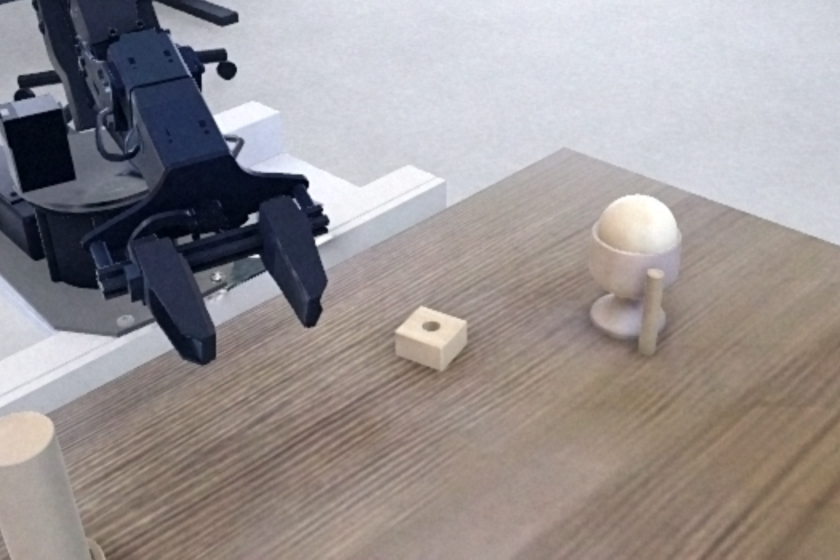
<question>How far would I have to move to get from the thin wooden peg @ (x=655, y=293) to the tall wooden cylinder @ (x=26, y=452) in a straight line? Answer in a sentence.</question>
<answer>It's about 32 centimetres.</answer>
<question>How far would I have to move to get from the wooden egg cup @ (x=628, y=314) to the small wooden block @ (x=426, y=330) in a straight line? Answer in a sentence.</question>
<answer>It's about 11 centimetres.</answer>
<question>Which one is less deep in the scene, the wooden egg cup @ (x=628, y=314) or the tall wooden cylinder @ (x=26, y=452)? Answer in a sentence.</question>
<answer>The tall wooden cylinder is nearer the lens.</answer>
